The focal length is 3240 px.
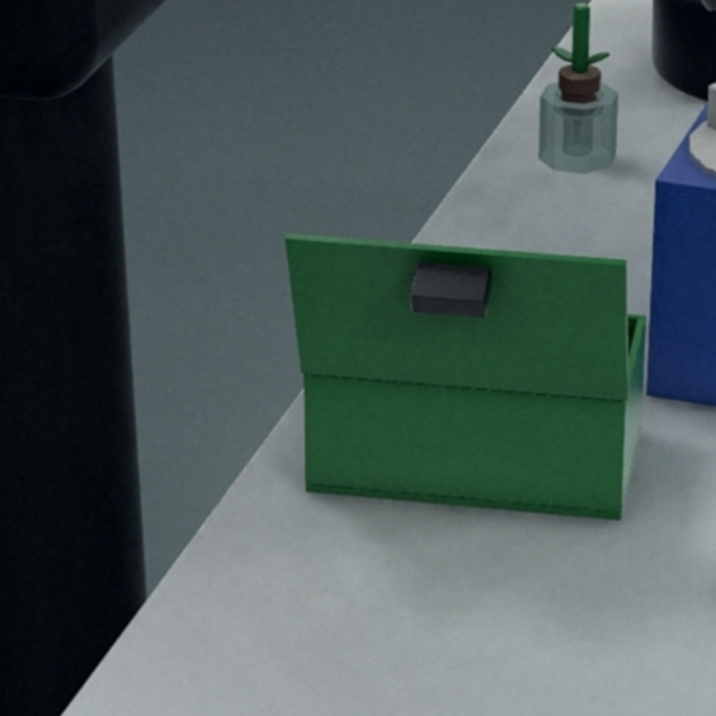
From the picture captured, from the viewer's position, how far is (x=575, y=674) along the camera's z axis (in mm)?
1529

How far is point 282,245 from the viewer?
3646 mm

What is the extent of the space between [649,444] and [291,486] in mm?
194

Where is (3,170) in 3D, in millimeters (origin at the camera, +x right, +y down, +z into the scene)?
(-214, -113, 1958)

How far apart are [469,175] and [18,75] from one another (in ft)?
1.03

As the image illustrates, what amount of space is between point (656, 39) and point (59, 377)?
0.46 metres

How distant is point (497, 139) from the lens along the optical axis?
2.08 meters

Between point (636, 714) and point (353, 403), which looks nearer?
point (636, 714)

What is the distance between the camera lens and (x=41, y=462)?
2054 millimetres

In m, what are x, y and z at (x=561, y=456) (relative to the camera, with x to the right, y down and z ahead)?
(0.103, 0.050, 1.641)

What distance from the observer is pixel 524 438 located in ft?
5.38

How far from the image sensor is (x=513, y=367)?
1613 mm

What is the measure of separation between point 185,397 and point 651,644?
1.81m

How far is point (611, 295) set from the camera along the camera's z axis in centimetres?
156.2

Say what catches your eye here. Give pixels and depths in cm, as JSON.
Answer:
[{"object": "seedling", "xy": [584, 84], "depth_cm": 201.4}, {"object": "jar", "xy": [560, 142], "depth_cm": 202.5}, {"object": "bin", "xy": [462, 345], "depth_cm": 160.7}]

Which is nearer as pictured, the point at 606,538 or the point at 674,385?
the point at 606,538

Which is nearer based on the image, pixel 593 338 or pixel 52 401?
pixel 593 338

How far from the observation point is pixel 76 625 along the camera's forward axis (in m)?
2.12
